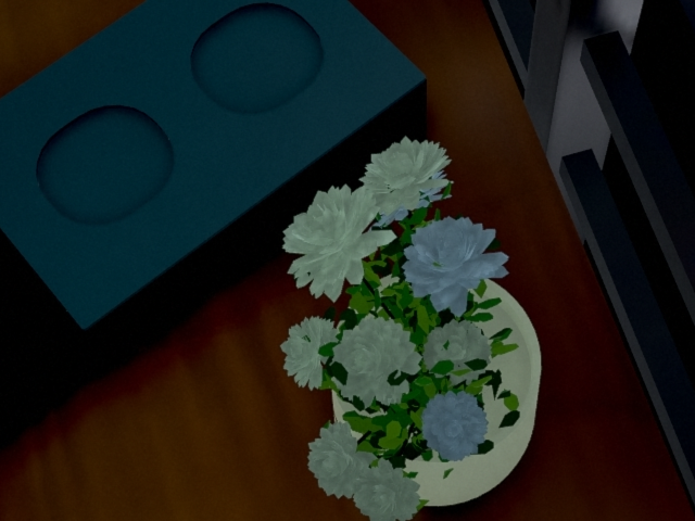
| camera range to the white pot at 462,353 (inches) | 24 |
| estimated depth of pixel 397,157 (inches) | 25 |
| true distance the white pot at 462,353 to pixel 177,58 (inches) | 11 |
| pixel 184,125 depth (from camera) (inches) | 30 |
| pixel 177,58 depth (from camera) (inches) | 31 |
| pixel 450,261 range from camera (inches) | 24 |
